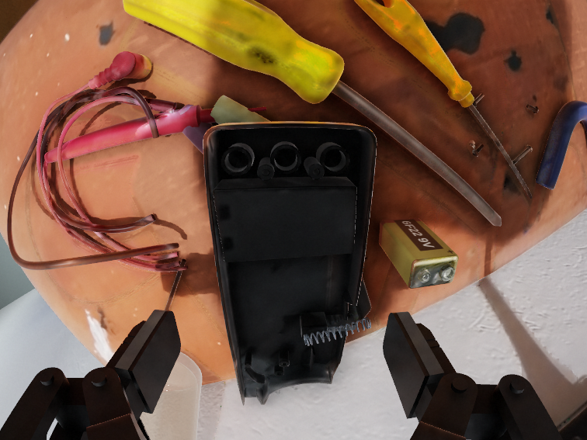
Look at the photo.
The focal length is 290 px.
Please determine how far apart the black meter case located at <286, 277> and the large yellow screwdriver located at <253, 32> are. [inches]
4.6
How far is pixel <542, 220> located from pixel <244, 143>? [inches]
8.9
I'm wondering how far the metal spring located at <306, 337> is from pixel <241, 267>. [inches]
2.0
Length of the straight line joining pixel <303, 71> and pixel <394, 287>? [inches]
5.6
